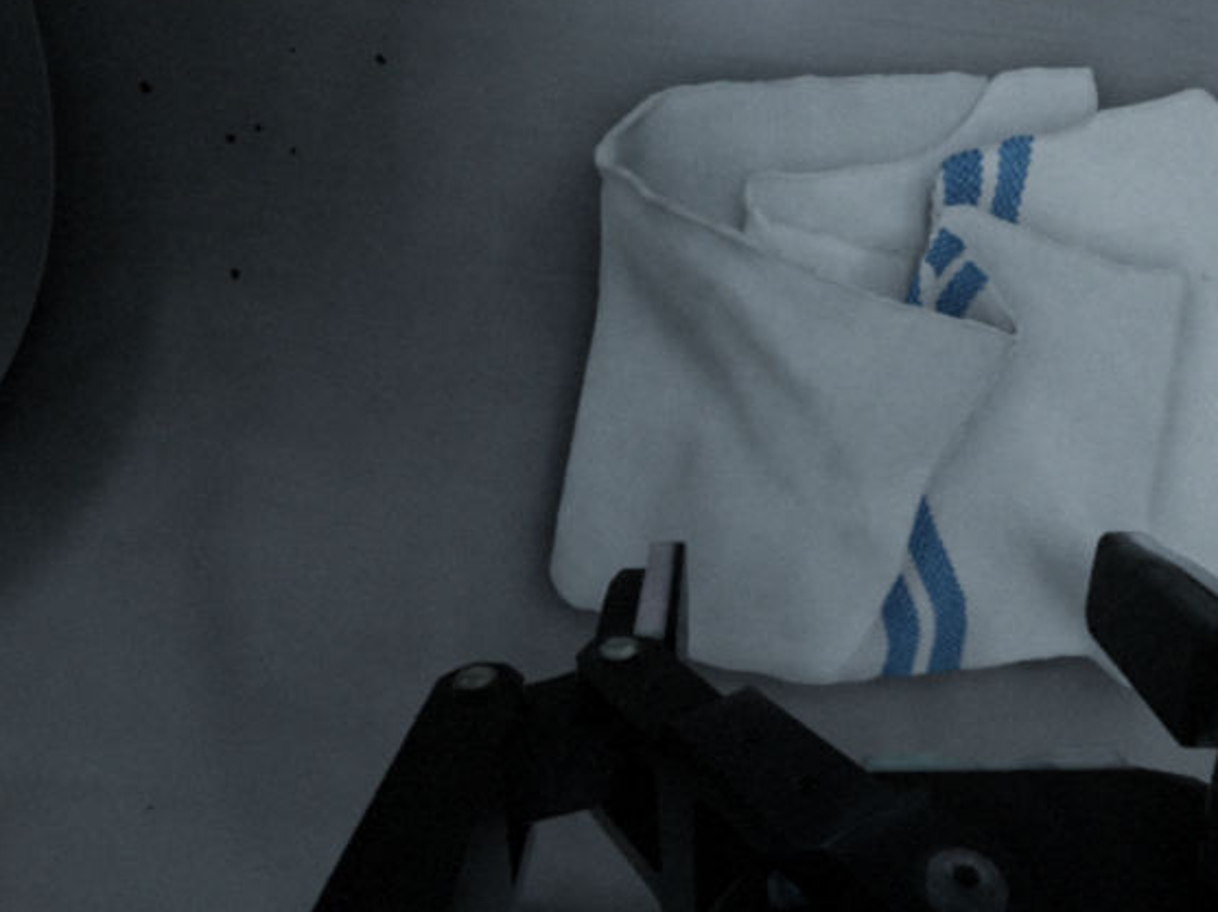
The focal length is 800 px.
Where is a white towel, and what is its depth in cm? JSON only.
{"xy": [945, 318], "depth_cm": 18.8}
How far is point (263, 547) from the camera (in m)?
0.255
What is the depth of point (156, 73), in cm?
21.7
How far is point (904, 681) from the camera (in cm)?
26.8
